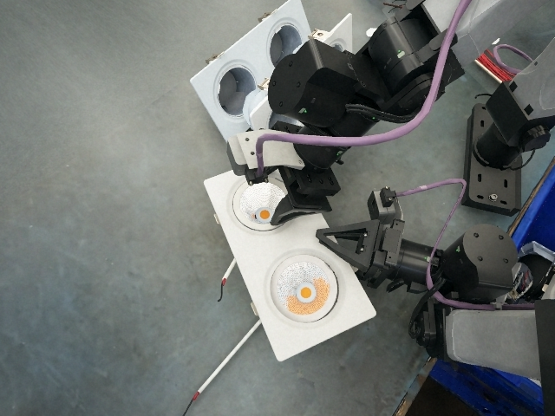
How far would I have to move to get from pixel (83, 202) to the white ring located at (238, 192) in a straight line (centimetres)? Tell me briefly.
Somewhere around 28.6 centimetres.

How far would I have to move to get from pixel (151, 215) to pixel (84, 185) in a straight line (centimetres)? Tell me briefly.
Somewhere around 13.4 centimetres.

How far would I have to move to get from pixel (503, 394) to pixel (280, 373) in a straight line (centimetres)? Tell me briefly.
Somewhere around 39.2 centimetres.

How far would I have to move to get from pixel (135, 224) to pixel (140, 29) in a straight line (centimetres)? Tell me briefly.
Somewhere around 45.6 centimetres.

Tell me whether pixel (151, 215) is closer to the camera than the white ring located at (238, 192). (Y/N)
N.

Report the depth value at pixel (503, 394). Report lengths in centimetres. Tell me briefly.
About 62.4 centimetres from the camera.

